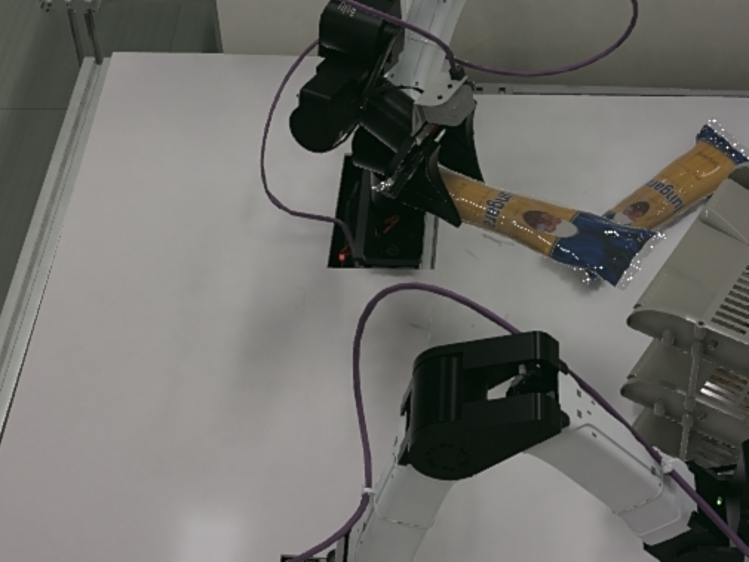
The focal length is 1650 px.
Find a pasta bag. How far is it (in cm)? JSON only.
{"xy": [617, 264], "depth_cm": 170.6}
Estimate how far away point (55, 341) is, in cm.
193.8
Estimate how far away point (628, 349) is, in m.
1.861
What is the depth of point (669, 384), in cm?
162.6
